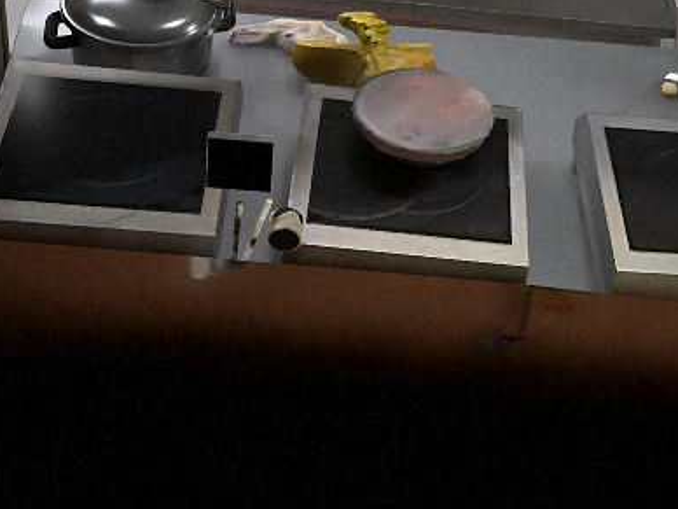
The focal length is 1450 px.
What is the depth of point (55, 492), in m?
2.354
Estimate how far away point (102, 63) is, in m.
2.391
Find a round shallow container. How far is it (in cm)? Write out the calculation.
Position in the image: (416, 123)
Edges: (352, 117), (494, 117)
Apparent span = 494 - 352 = 142 px
Physical span ≈ 21.8 cm
Depth = focal length · physical span / apparent span = 1450 · 21.8 / 142 = 222.6 cm
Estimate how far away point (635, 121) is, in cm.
239.6
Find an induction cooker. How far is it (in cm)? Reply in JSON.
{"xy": [112, 135], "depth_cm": 215.5}
